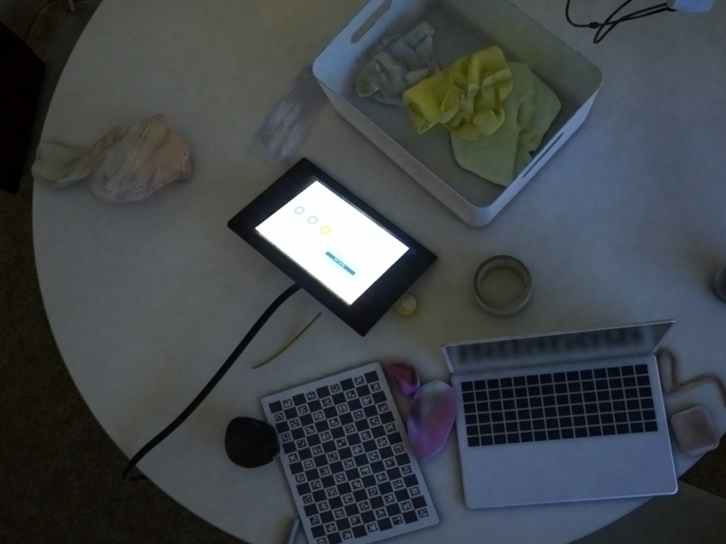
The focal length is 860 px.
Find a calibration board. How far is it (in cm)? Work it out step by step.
Position in the image: (348, 505)
Opposite edges: (322, 378), (377, 540)
Span in pixels = √((377 - 322)² + (540 - 378)²) = 171 px
Real span ≈ 27.6 cm
Distance from the camera = focal length · real span / span in pixels = 860 · 27.6 / 171 = 138.8 cm
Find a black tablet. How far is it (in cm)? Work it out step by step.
Position in the image: (329, 234)
Opposite edges: (266, 188), (401, 297)
Span in pixels = √((401 - 266)² + (297 - 188)²) = 174 px
Real span ≈ 30.3 cm
Distance from the camera = focal length · real span / span in pixels = 860 · 30.3 / 174 = 149.8 cm
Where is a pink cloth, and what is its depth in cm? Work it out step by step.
Position in the image: (124, 176)
Opposite edges: (88, 174), (187, 145)
Span in pixels = √((187 - 88)² + (174 - 145)²) = 103 px
Real span ≈ 18.5 cm
Distance from the camera = focal length · real span / span in pixels = 860 · 18.5 / 103 = 154.5 cm
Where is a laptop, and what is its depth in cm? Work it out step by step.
Position in the image: (593, 450)
Opposite edges: (456, 429), (664, 407)
Span in pixels = √((664 - 456)² + (429 - 407)²) = 209 px
Real span ≈ 31.8 cm
Distance from the camera = focal length · real span / span in pixels = 860 · 31.8 / 209 = 130.9 cm
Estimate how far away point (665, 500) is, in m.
1.553
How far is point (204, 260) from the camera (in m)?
1.557
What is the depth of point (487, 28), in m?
1.504
